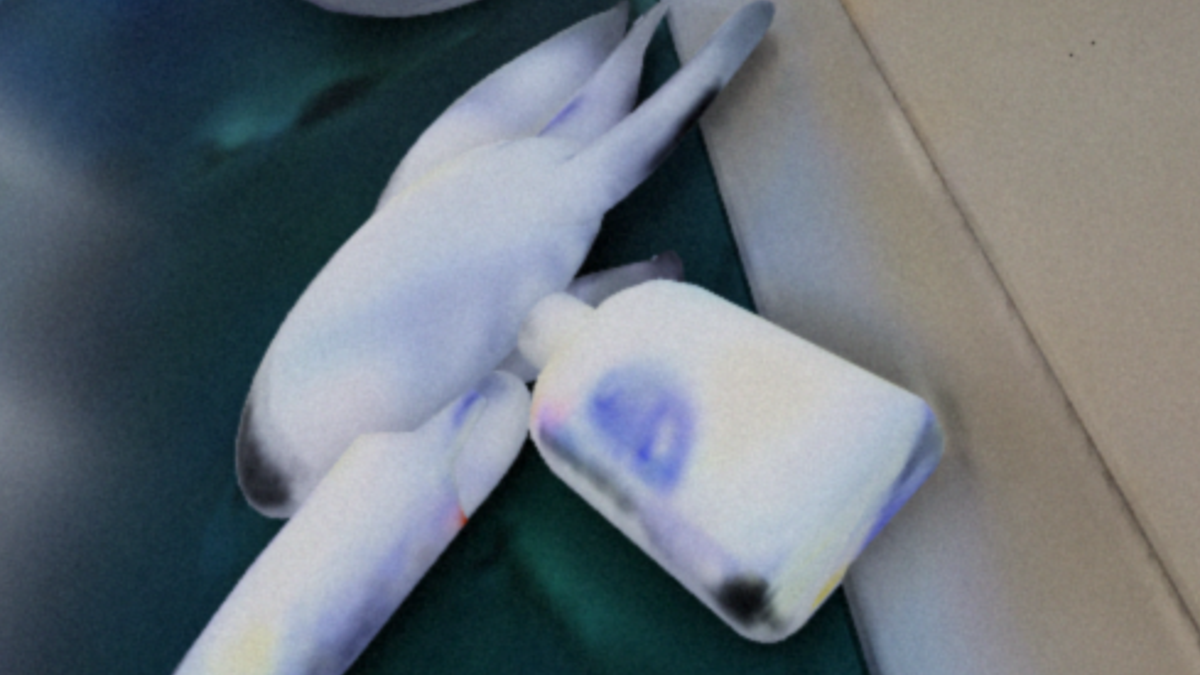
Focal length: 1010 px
> How wide is the white bottle @ (653, 445) where the fingers would close on it?
approx. 1.4 inches
> Ranking the white bottle @ (653, 445) and the white gloves @ (499, 170) by distance from the camera, which comes out farther?
the white gloves
